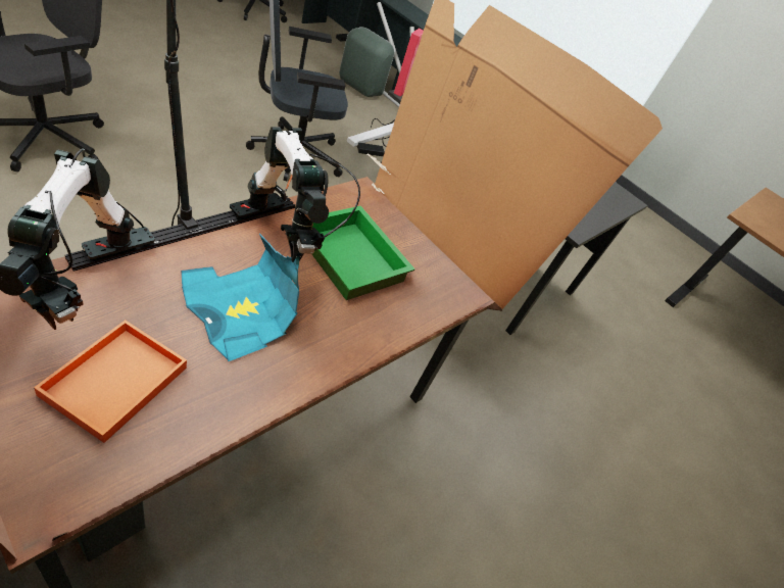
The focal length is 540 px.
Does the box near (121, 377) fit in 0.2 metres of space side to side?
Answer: nope
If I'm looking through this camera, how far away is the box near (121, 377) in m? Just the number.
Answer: 1.44
